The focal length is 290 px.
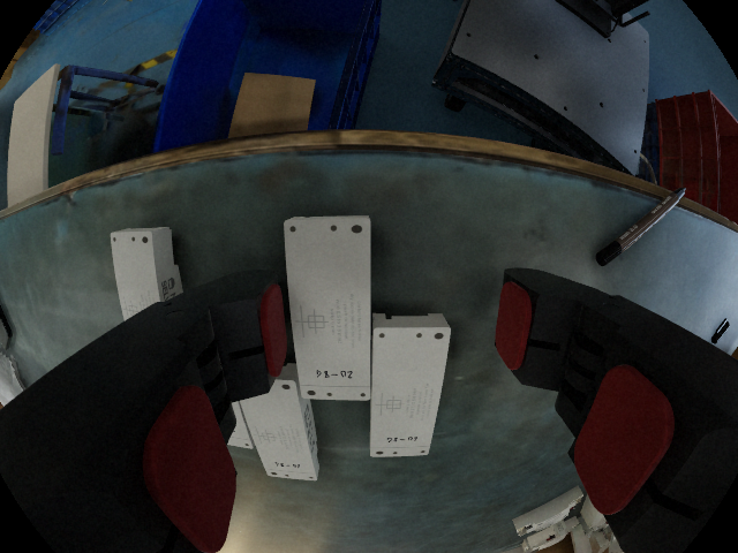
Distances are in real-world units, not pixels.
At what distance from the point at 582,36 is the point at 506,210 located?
69.0 centimetres

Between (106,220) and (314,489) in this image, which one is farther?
(314,489)

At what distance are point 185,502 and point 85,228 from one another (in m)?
0.220

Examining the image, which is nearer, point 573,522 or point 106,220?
point 106,220

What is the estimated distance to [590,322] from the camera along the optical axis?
69mm

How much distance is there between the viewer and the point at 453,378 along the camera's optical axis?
0.543ft

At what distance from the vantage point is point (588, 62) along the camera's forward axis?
1.234ft

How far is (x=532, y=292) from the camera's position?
9.5 centimetres

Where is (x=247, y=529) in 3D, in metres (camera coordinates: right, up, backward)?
(-0.150, -0.313, -0.236)

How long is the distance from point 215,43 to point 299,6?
0.869 feet

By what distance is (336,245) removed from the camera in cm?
11.9

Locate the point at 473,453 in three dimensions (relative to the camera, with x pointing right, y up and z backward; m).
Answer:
(0.082, -0.139, -0.187)

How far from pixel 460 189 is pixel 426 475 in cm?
21.4

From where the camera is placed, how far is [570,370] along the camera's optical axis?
7.7 cm

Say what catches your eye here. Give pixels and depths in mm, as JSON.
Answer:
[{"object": "labelled white component", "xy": [326, 351], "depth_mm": 132}]

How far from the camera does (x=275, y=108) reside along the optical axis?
2.506ft

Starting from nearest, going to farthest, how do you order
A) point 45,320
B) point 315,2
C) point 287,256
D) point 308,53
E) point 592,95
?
point 287,256
point 45,320
point 592,95
point 315,2
point 308,53

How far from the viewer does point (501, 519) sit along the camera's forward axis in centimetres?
22.9
